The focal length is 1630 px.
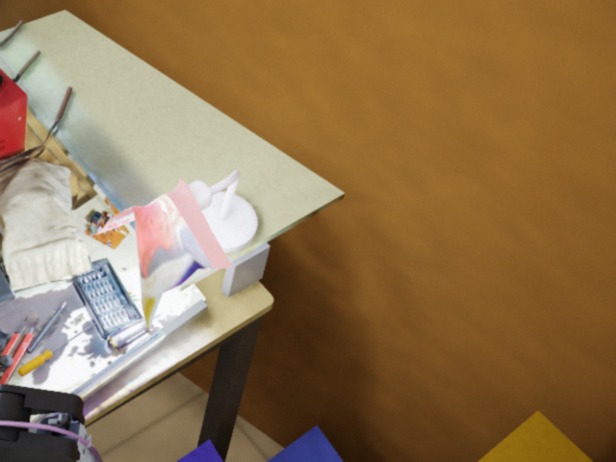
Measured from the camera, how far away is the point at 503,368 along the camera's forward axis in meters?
2.681

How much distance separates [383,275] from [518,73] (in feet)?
1.893

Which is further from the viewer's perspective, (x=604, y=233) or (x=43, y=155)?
(x=43, y=155)

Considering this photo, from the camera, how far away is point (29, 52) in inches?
104.54

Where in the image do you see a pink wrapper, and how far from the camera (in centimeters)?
(166, 252), 221.8 centimeters

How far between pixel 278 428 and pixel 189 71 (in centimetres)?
86.4

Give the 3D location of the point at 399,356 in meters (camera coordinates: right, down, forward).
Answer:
(0.160, 0.219, 2.837)

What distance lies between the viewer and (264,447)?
128.60 inches

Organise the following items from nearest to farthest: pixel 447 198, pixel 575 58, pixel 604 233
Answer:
pixel 575 58 → pixel 604 233 → pixel 447 198

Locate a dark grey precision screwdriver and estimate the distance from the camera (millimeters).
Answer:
[46,329], 2404 millimeters

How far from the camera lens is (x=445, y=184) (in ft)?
8.154

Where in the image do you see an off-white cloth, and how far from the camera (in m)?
(27, 212), 2.498 m

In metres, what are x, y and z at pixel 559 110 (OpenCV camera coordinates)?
(0.347, -0.167, 2.247)

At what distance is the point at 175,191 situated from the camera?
2.239 metres

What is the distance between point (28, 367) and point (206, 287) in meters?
0.337

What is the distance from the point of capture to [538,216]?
94.68 inches

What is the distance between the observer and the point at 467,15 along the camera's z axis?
7.353 ft

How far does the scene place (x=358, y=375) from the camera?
9.682 ft

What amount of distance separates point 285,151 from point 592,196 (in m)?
0.574
